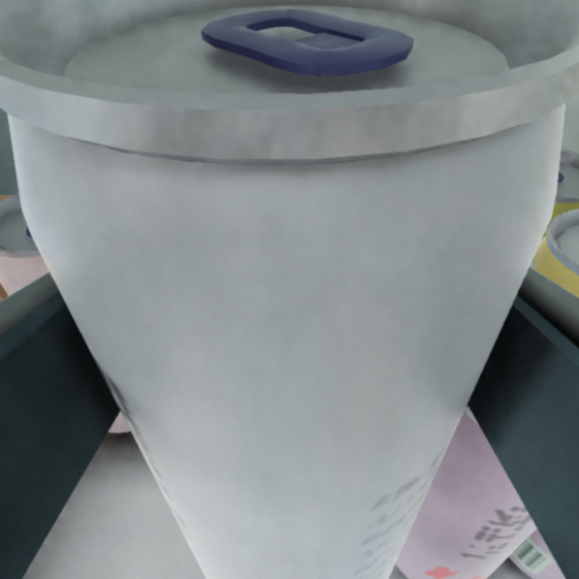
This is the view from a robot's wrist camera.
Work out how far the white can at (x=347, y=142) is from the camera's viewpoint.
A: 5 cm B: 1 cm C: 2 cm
C: 2 cm
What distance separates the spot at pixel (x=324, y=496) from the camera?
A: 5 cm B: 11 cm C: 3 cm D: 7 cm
A: 5 cm
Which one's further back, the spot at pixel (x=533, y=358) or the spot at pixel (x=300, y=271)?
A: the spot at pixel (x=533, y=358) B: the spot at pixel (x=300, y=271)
A: the spot at pixel (x=533, y=358)
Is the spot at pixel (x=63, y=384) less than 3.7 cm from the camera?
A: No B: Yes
A: No
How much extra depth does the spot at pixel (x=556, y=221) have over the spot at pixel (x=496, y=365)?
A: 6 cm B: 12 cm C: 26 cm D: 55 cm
B: 12 cm
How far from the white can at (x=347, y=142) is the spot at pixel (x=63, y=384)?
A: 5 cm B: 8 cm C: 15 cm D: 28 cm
A: 5 cm
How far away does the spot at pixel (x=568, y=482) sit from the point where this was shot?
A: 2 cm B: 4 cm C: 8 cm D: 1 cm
B: 4 cm
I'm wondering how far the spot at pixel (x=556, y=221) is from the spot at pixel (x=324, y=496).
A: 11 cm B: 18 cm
B: 18 cm
